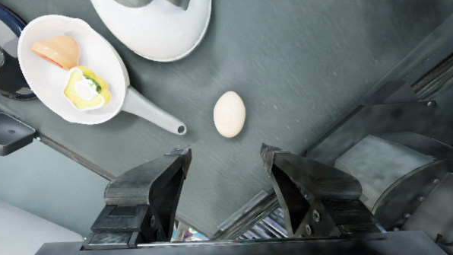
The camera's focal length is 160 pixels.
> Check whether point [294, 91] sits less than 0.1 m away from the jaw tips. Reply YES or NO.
NO.
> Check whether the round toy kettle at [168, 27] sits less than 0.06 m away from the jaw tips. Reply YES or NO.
NO.
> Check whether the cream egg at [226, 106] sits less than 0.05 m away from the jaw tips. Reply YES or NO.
NO.
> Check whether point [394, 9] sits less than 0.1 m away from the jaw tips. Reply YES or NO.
NO.
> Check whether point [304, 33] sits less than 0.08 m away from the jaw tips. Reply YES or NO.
NO.
